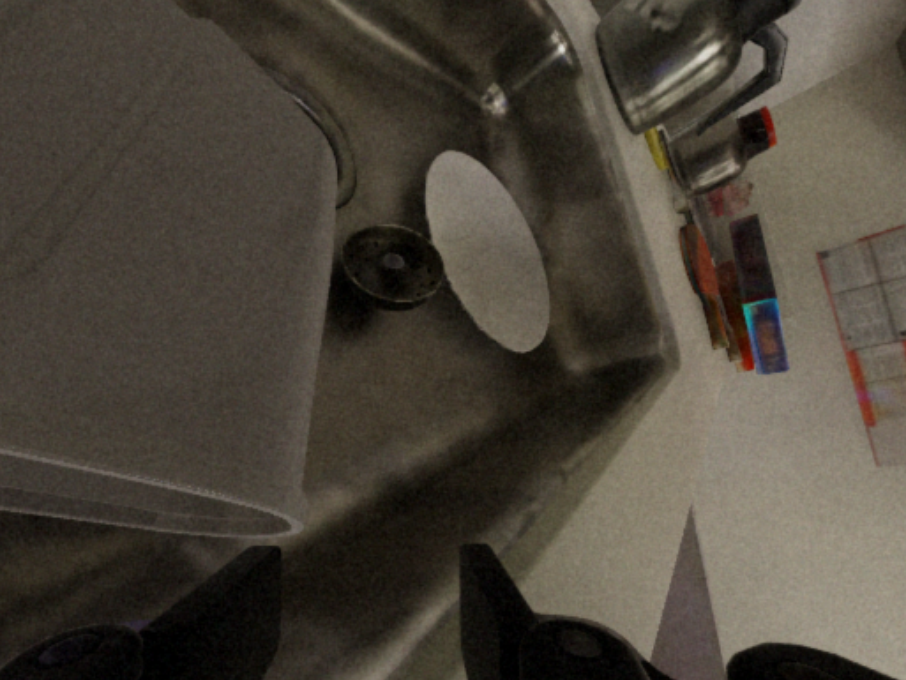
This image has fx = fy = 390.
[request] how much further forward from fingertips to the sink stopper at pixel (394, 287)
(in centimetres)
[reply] 21.2
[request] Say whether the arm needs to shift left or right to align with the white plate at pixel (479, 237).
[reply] right
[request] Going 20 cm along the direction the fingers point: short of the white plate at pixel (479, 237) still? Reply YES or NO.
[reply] YES
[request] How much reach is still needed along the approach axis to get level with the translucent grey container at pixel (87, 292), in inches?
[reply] 0.3
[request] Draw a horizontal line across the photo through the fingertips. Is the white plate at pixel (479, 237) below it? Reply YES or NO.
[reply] NO
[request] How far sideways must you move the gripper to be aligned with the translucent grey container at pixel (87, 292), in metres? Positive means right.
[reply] -0.075
